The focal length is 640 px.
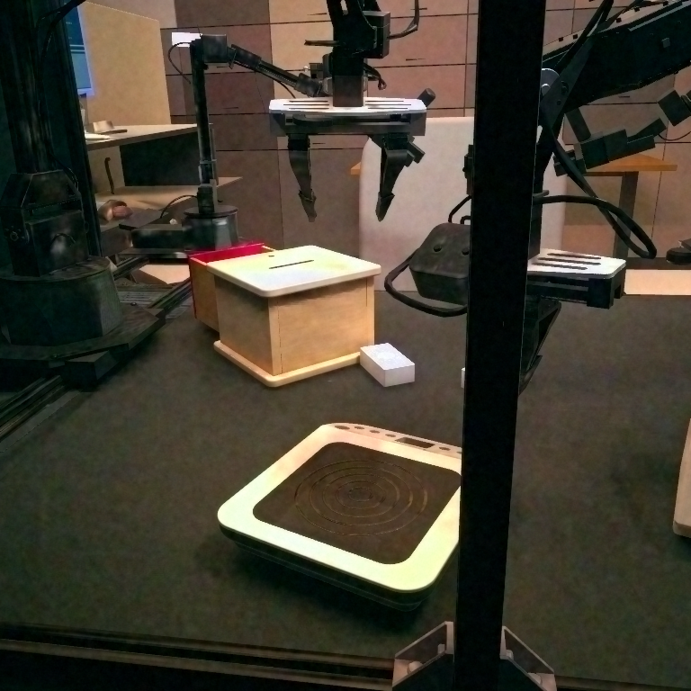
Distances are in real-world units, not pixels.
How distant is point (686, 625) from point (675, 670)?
0.037m

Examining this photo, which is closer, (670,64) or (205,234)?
(670,64)

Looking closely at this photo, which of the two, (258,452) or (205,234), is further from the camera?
(205,234)

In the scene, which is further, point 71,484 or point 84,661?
point 71,484

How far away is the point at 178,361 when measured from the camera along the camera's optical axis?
0.764m

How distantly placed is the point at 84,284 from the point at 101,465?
0.249 metres

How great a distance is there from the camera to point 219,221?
3.918 ft

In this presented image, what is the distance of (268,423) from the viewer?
610 mm

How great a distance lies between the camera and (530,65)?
20.4cm

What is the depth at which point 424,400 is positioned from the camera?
646 millimetres

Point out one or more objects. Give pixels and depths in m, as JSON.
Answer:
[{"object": "wooden box", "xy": [303, 292], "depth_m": 0.678}, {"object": "white toy stove", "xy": [336, 512], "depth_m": 0.418}]

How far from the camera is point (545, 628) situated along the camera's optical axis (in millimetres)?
367

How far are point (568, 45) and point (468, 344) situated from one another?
274 mm

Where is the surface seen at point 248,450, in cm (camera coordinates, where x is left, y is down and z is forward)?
(8.5, 9.2, 56.4)

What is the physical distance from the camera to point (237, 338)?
74.2 cm

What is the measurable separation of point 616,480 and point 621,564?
10.2 cm

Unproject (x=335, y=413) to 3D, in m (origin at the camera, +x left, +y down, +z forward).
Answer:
(0.010, 0.066, 0.625)

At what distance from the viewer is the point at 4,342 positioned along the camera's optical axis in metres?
0.721
